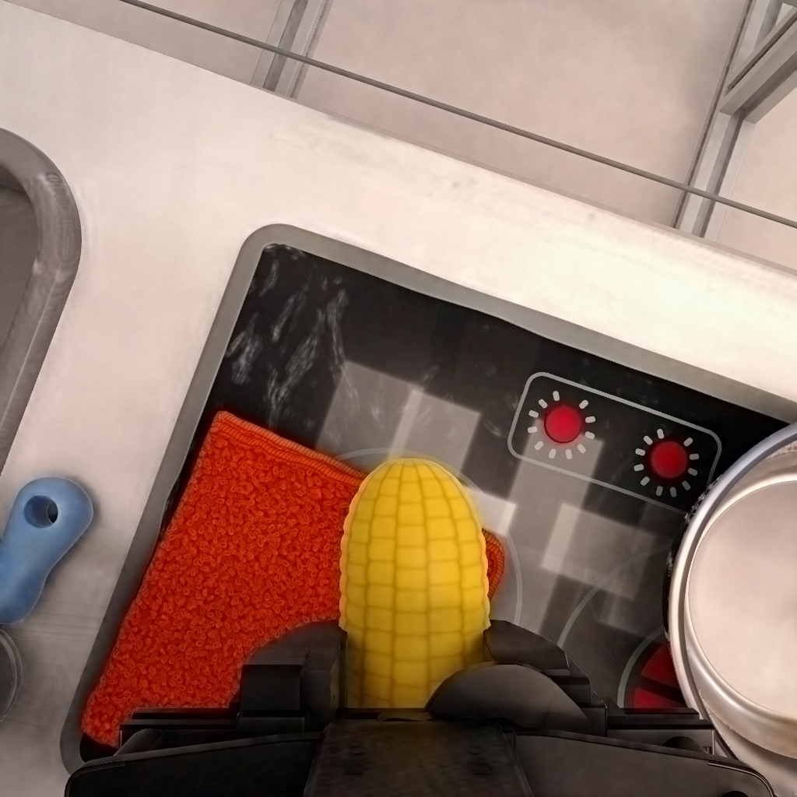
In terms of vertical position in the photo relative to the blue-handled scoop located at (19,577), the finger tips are further down.
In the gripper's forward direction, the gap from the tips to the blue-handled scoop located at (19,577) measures 5.5cm.
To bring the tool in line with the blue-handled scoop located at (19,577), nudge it left.
